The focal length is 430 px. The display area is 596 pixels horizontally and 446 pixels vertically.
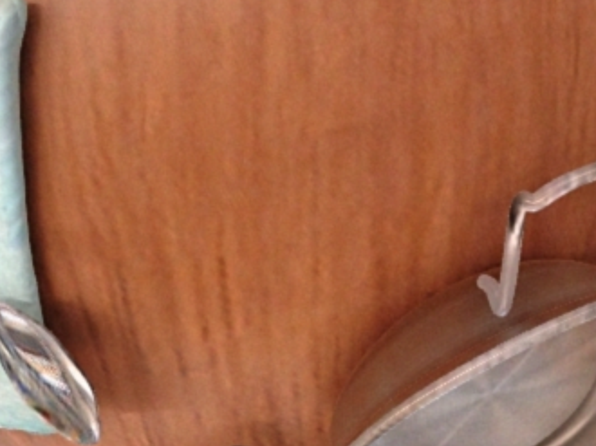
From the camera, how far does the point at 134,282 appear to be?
3.40 inches

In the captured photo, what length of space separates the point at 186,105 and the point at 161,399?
70mm

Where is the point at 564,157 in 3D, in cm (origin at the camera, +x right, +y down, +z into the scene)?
(5.8, -1.3, 8.1)

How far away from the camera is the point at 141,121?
76mm

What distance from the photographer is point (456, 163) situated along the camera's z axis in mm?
81

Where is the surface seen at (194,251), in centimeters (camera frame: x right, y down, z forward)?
(-2.1, 0.6, 8.5)

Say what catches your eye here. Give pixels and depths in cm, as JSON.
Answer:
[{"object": "silver metal container", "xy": [515, 347], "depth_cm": 5.6}]

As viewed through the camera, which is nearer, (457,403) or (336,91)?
(336,91)

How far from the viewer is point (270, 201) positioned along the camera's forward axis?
0.082 metres

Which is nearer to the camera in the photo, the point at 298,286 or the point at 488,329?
the point at 488,329

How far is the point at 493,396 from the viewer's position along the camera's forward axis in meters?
0.101

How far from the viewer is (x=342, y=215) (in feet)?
0.273

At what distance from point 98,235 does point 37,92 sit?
0.102 ft

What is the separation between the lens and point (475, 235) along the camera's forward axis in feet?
0.283

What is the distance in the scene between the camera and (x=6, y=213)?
0.240ft

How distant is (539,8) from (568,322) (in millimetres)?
62
